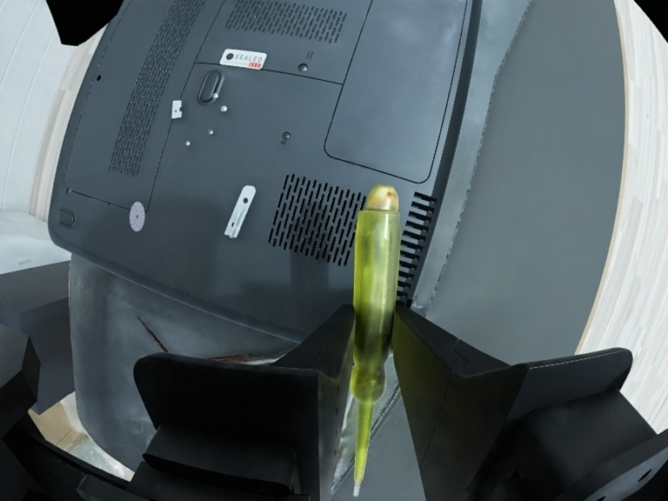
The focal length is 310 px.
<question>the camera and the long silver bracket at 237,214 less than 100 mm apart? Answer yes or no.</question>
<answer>No</answer>
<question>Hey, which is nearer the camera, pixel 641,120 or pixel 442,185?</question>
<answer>pixel 442,185</answer>
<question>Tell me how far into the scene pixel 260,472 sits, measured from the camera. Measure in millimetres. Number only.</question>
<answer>35</answer>
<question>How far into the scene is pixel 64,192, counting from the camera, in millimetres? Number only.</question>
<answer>146</answer>
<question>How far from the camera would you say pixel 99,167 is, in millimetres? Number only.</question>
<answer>144</answer>
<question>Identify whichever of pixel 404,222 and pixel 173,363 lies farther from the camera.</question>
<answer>pixel 404,222</answer>
